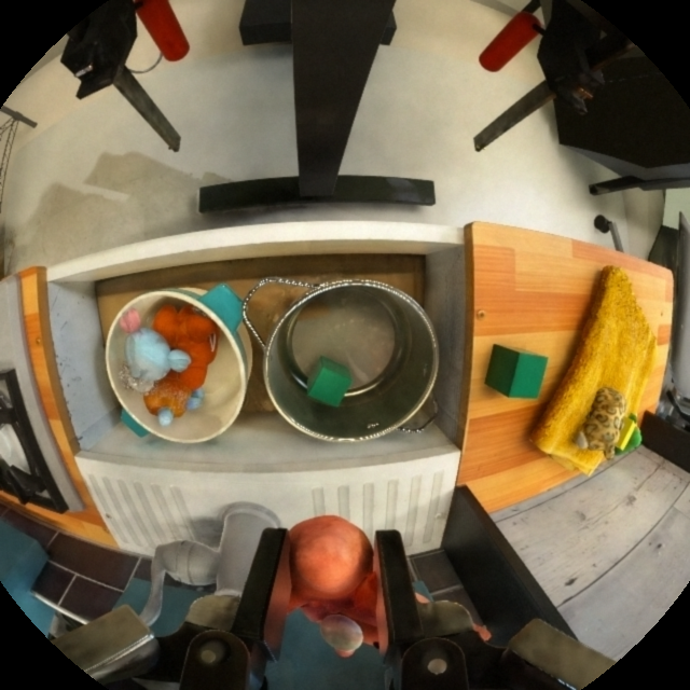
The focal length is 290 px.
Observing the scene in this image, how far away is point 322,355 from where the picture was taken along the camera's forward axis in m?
0.27

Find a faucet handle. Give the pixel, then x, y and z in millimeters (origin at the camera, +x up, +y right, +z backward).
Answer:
[188, 560], at (-133, -97, -125)

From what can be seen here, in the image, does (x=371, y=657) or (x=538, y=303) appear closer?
(x=371, y=657)

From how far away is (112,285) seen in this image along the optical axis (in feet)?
0.69

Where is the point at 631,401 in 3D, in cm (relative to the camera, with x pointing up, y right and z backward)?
(-6.2, 31.2, -19.9)

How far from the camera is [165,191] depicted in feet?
2.00

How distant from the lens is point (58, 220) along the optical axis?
0.55 m

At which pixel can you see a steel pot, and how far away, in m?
(398,334), 0.267 m

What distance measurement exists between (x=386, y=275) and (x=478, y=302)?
3.81 inches

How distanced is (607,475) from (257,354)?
419 mm

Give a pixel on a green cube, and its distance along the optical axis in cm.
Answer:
(326, 374), 23.7 cm

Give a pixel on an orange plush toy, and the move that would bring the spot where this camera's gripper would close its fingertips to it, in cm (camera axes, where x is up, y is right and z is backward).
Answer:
[203, 332], offset (7.0, -9.6, -11.4)

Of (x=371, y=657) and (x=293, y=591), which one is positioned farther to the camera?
(x=371, y=657)

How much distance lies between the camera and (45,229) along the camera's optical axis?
54.5 cm

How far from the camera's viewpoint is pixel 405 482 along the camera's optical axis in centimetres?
19.3

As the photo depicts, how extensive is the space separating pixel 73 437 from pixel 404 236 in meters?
0.31

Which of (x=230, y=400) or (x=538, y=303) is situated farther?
(x=230, y=400)

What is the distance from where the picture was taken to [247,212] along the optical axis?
2.166ft

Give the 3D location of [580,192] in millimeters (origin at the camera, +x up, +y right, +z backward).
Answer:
(611, 943, -763)

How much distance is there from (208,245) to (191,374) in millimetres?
98

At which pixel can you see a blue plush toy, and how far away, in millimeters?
(149,362), 178 millimeters

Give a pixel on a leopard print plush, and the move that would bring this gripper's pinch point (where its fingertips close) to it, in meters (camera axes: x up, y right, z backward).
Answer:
(612,404), offset (0.012, 0.227, -0.090)

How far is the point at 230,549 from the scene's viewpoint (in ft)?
0.46
